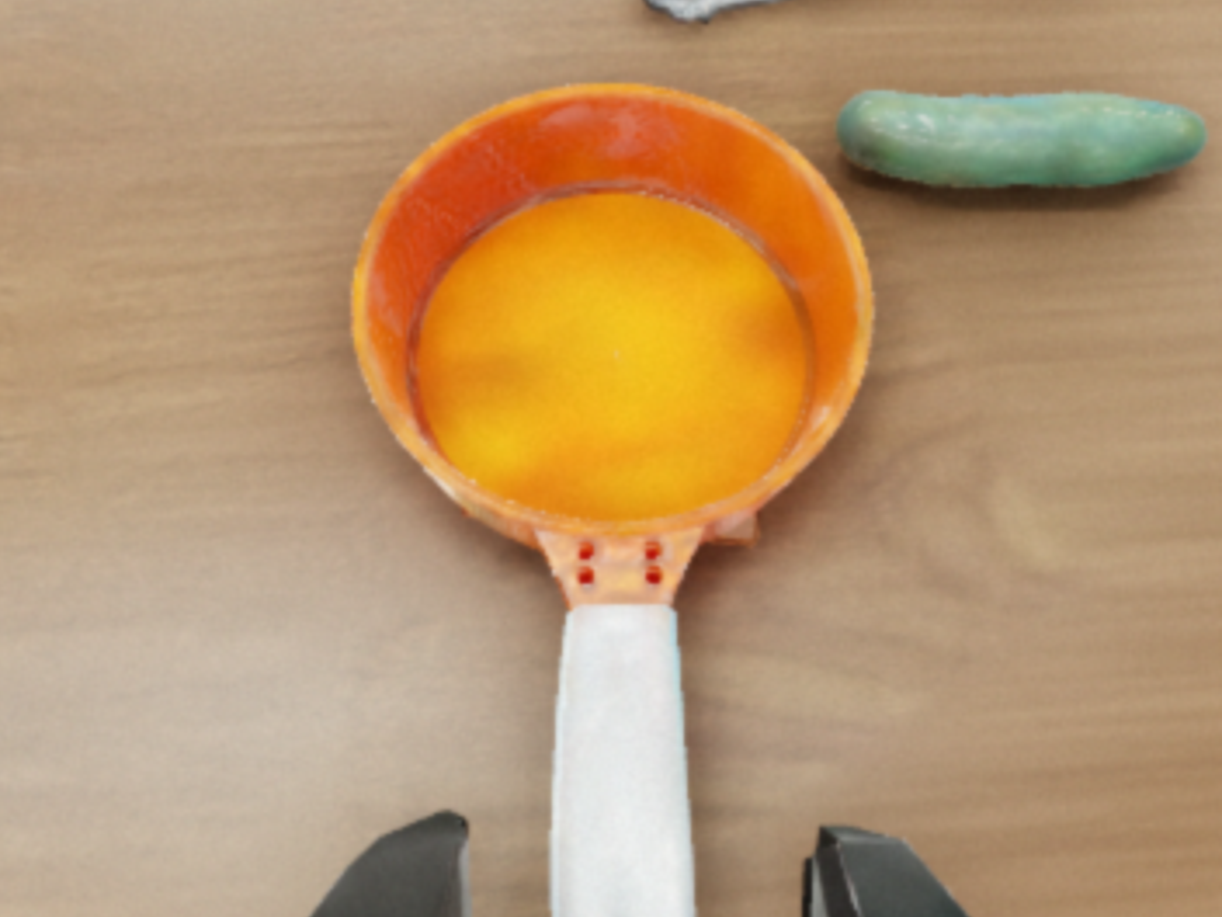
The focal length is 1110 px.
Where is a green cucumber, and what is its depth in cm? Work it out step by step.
Location: (1008, 147)
Edges: (837, 137), (1204, 143)
Apparent size = √((1204 − 837)² + (143 − 137)²) = 367 px
Physical size ≈ 7.5 cm
Distance from the camera = focal length × physical size / apparent size = 1110 × 7.5 / 367 = 22.7 cm
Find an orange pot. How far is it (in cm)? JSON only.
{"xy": [612, 394], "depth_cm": 21.4}
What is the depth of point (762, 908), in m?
0.180
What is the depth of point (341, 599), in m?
0.199
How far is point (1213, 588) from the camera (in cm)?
20.3
